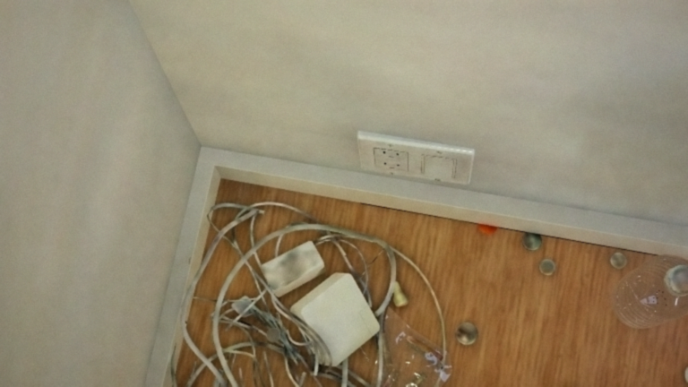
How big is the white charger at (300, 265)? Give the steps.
Physical size ≈ 6.0 cm
Edge pixels: (268, 282), (319, 256)
Size in pixels = √((319 − 268)² + (282 − 256)²) = 57 px
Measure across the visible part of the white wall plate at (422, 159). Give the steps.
Physical size ≈ 10.9 cm
Edge pixels: (359, 149), (471, 167)
Size in pixels = √((471 − 359)² + (167 − 149)²) = 113 px
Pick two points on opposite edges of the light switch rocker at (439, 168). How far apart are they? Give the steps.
Physical size ≈ 2.7 cm
Edge pixels: (424, 166), (452, 170)
Size in pixels = √((452 − 424)² + (170 − 166)²) = 28 px
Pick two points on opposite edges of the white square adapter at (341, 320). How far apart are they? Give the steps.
Physical size ≈ 7.6 cm
Edge pixels: (316, 286), (360, 346)
Size in pixels = √((360 − 316)² + (346 − 286)²) = 74 px
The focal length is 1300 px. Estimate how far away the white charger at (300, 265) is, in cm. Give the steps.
Distance from the camera = focal length × physical size ÷ size in pixels = 1300 × 6.0 ÷ 57 = 136.8 cm
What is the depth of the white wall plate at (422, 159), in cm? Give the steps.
Distance from the camera = focal length × physical size ÷ size in pixels = 1300 × 10.9 ÷ 113 = 125.4 cm
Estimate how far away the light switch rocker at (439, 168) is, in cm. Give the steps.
Distance from the camera = focal length × physical size ÷ size in pixels = 1300 × 2.7 ÷ 28 = 125.4 cm
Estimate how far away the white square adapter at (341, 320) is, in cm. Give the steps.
Distance from the camera = focal length × physical size ÷ size in pixels = 1300 × 7.6 ÷ 74 = 133.5 cm
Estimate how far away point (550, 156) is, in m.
1.172
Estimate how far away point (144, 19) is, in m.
1.017
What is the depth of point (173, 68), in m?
1.124
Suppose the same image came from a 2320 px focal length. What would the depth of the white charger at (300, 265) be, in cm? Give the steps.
Distance from the camera = focal length × physical size ÷ size in pixels = 2320 × 6.0 ÷ 57 = 244.2 cm
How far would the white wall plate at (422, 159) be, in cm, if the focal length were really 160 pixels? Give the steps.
Distance from the camera = focal length × physical size ÷ size in pixels = 160 × 10.9 ÷ 113 = 15.4 cm
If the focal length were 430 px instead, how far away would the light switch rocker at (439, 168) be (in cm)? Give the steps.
Distance from the camera = focal length × physical size ÷ size in pixels = 430 × 2.7 ÷ 28 = 41.5 cm
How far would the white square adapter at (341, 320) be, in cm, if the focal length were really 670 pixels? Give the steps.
Distance from the camera = focal length × physical size ÷ size in pixels = 670 × 7.6 ÷ 74 = 68.8 cm
